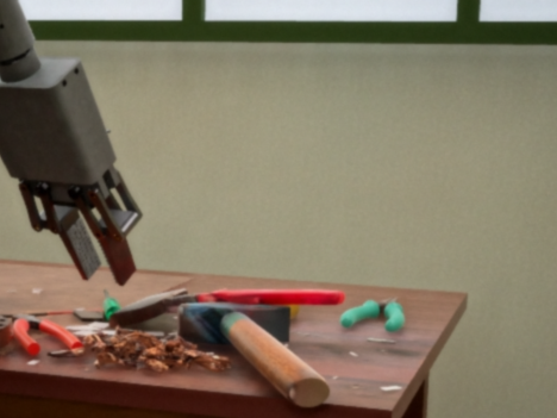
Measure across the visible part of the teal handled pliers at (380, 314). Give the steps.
True span ~ 6.7 cm
Endpoints: (341, 314), (403, 314)
Span in pixels = 403 - 341 = 62 px
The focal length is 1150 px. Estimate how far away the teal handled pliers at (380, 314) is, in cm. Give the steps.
Depth = focal length * true span / span in pixels = 1150 * 6.7 / 62 = 124.3 cm
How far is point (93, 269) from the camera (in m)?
1.031
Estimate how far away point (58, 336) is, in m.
1.090
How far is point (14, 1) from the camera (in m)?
0.857
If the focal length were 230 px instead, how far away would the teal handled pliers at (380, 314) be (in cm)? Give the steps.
Depth = focal length * true span / span in pixels = 230 * 6.7 / 62 = 24.9 cm
